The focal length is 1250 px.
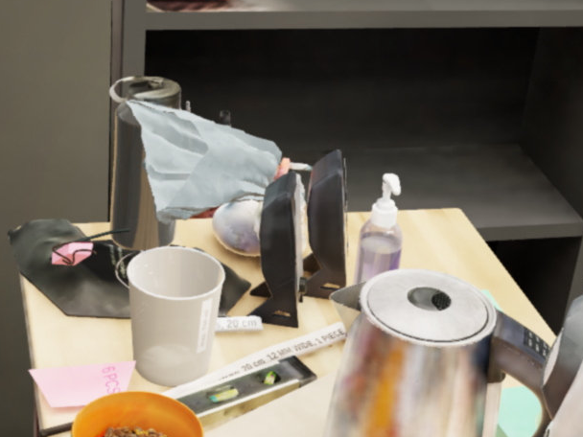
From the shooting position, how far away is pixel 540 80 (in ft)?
8.407

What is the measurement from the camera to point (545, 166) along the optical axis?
8.383 feet

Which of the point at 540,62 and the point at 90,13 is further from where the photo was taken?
the point at 540,62

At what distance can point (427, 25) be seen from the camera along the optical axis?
2.104 meters

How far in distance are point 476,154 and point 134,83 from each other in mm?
1300

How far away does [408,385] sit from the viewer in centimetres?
104.0

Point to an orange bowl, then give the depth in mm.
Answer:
(155, 432), 1175 mm

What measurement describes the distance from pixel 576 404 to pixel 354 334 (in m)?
0.316

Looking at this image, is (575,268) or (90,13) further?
(575,268)

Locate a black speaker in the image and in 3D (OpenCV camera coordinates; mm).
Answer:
[287,295], at (-5, 85, 1382)

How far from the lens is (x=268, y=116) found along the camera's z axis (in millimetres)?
2503

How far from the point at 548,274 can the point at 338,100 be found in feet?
1.824

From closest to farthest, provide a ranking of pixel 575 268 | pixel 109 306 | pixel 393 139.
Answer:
pixel 109 306 → pixel 575 268 → pixel 393 139

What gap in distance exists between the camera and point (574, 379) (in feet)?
2.703

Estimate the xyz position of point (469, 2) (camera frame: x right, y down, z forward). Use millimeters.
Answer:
(305, -371, 2147)

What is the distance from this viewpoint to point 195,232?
1.568 m

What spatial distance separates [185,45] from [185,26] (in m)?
0.388

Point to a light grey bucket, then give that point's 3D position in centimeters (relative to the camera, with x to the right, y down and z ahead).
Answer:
(156,277), at (-14.2, 6.2, 131.2)

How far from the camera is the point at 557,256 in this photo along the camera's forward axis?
2.515m

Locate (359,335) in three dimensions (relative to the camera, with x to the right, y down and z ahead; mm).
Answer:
(57, 100, 1063)
